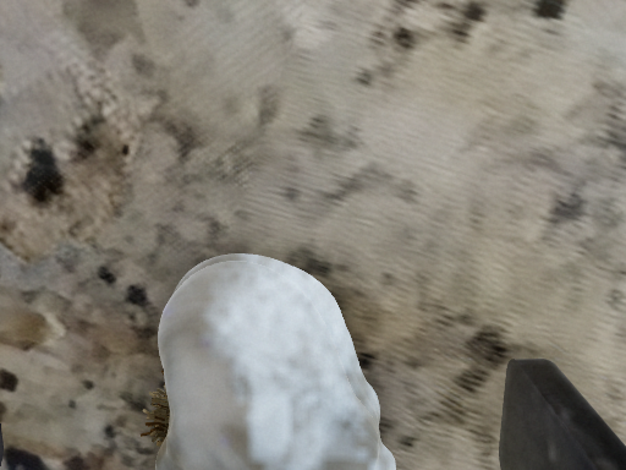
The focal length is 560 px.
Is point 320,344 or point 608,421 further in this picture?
point 608,421

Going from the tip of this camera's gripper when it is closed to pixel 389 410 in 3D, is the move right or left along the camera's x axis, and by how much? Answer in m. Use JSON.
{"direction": "right", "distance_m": 0.028}

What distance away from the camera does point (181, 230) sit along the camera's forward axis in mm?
115

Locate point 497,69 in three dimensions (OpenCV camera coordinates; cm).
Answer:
(3.5, -3.2, 10.7)

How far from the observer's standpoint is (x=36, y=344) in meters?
0.122

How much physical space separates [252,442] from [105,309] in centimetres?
5.4

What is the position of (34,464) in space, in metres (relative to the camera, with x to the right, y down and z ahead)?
(-0.064, 0.052, 0.128)

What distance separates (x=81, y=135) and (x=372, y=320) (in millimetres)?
70

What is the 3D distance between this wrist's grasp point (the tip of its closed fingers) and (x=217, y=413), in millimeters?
26

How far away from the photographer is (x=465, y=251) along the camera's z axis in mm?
115

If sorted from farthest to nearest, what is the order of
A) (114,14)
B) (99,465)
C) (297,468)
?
(99,465) > (114,14) > (297,468)

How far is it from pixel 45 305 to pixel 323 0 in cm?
8.4

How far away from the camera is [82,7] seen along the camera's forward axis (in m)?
0.106

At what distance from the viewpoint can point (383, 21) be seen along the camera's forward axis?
106mm

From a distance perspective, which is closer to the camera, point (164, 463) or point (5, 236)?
point (164, 463)

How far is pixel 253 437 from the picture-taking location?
82mm

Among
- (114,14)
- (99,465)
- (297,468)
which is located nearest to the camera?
(297,468)

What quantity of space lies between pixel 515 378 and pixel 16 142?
0.103 metres

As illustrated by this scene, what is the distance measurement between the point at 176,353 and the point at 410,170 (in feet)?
0.186

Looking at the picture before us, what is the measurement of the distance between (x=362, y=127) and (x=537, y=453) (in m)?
0.064

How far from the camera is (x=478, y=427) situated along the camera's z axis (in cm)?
12.4

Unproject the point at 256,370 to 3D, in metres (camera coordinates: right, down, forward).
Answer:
(-0.008, 0.020, 0.083)

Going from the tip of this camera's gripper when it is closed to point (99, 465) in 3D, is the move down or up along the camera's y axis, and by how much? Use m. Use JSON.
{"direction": "down", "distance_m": 0.026}

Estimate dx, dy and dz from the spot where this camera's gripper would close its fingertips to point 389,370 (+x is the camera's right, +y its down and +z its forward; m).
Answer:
(0.028, 0.003, 0.013)

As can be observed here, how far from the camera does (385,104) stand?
109 mm

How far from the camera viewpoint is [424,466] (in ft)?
0.414
